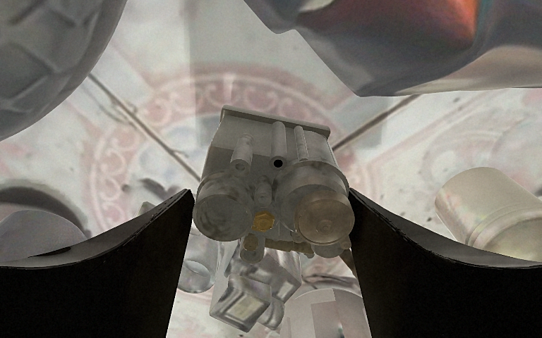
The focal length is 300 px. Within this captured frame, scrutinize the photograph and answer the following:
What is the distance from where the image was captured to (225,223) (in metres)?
0.14

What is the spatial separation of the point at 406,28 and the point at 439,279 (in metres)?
0.08

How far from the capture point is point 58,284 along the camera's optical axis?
60mm

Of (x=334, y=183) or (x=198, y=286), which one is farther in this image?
(x=198, y=286)

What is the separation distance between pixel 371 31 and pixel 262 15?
0.131ft

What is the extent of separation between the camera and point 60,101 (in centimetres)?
17.9

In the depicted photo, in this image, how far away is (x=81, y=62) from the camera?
6.18 inches

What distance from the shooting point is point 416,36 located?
97 millimetres

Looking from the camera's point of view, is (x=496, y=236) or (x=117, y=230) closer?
(x=117, y=230)

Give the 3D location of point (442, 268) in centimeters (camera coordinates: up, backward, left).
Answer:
(-2.3, -7.0, -4.0)

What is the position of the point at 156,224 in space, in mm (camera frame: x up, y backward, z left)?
(-20, -106, 41)

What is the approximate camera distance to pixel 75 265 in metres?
0.07

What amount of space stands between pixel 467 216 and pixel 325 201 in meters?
0.14

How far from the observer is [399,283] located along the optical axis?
0.302 ft

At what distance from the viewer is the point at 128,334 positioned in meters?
0.09

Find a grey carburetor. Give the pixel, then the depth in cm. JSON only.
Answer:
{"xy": [242, 170], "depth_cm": 12.9}

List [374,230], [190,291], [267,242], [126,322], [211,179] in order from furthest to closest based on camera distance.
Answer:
[190,291]
[267,242]
[211,179]
[374,230]
[126,322]

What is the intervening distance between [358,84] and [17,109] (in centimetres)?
17.3
